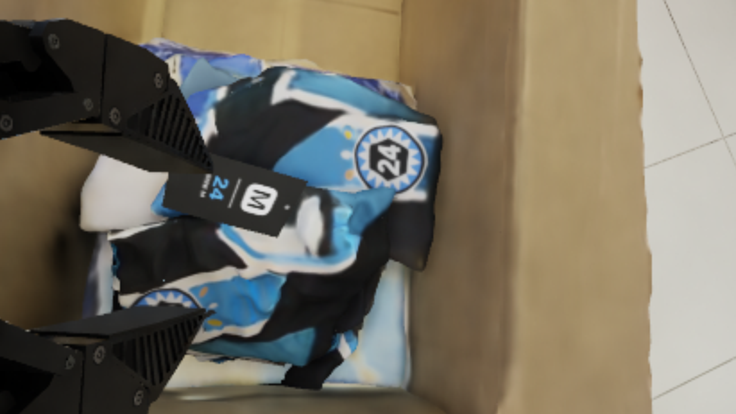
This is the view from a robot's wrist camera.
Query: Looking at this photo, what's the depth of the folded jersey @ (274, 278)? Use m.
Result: 0.398 metres.
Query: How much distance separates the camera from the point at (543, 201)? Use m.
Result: 0.340 metres.
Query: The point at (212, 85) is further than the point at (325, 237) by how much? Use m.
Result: 0.078 metres.
